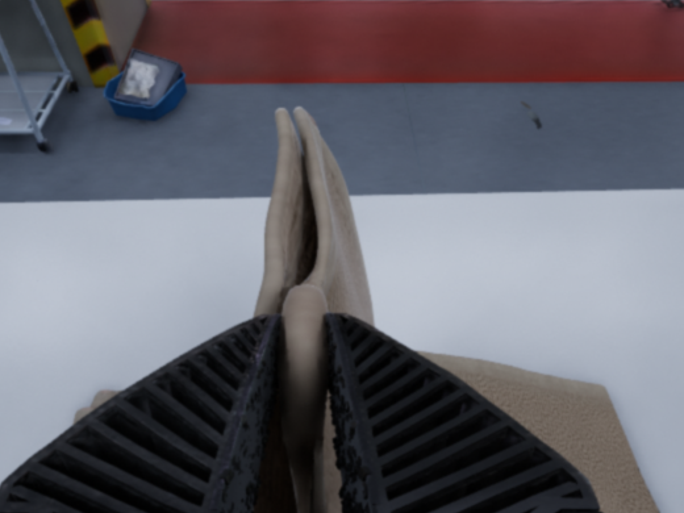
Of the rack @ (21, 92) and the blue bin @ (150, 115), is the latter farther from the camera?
yes
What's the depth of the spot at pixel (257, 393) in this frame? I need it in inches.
3.1 in
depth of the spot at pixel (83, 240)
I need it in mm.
461 mm
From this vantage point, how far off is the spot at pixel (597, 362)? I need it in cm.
40.6 cm
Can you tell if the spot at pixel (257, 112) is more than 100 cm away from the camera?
yes
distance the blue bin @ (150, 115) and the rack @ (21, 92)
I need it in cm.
42.3 cm
